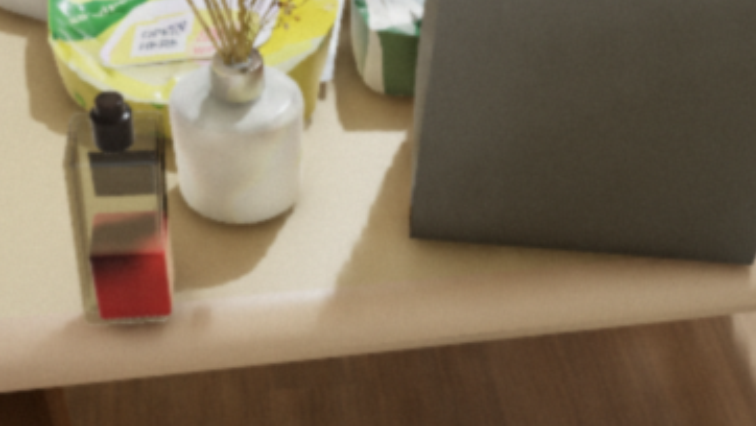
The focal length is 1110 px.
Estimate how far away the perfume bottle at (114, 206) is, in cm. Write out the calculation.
Real size ~ 4.6 cm
Edge pixels: (69, 210), (167, 203)
Size in pixels = sqrt((167 - 69)**2 + (210 - 203)**2) = 98 px
Depth = focal length * real size / size in pixels = 1110 * 4.6 / 98 = 52.1 cm
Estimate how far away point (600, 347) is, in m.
1.58
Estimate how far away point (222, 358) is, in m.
0.61
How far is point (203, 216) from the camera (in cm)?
66.6
